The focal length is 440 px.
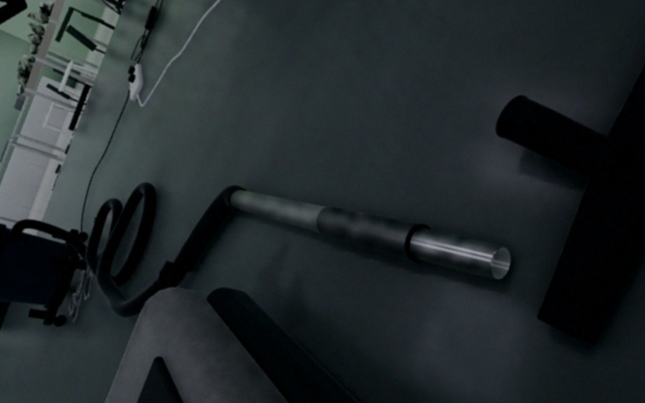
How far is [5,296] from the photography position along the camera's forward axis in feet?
5.407

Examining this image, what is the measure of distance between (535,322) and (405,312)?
0.449ft

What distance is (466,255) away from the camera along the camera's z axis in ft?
1.294

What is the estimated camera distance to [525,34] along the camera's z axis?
46.1cm

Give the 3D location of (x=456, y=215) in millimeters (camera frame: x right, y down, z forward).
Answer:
(138, 15, 459)

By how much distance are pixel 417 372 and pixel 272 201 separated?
0.347 metres

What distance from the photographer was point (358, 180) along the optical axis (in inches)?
23.52

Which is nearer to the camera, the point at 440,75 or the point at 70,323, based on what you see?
the point at 440,75

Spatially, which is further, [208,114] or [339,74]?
[208,114]

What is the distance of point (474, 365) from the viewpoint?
0.395 meters

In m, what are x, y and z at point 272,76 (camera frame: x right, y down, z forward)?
(-0.106, -0.265, 0.921)

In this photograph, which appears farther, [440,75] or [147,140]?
[147,140]

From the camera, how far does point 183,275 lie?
909 millimetres

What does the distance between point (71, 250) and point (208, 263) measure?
1.223m

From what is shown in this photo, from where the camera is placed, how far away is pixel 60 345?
1.732m

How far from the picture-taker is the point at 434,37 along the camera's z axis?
0.567 m

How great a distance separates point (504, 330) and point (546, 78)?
241mm
